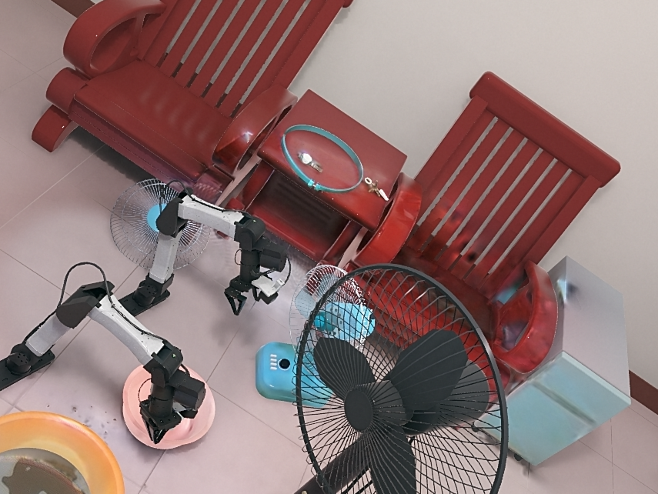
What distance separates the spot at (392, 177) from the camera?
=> 2.70 metres
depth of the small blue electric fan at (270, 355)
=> 2.33 metres
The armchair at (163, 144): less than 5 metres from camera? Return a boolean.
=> True
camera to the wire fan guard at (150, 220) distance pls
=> 2.38 metres
